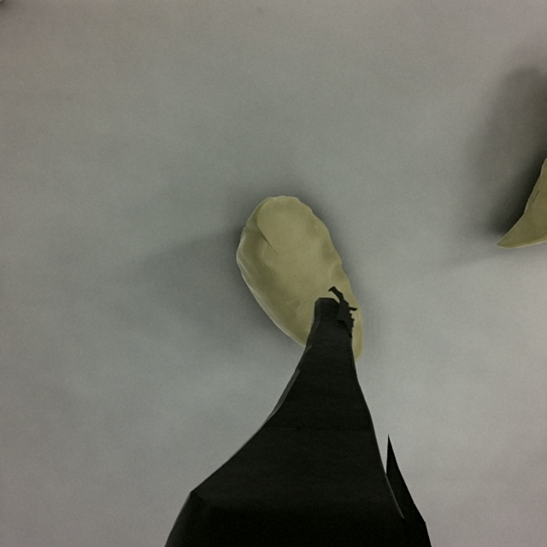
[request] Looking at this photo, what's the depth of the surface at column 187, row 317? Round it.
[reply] 0.19m.
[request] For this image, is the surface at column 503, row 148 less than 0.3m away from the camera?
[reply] Yes.
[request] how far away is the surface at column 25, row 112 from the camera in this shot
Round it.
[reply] 0.18m.
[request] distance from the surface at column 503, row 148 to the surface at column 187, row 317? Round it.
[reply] 0.12m.
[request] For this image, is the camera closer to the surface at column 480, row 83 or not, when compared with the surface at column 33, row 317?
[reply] Yes.
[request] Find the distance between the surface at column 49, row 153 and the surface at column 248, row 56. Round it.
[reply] 0.07m.
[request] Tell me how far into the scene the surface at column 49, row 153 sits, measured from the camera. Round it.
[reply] 0.18m.
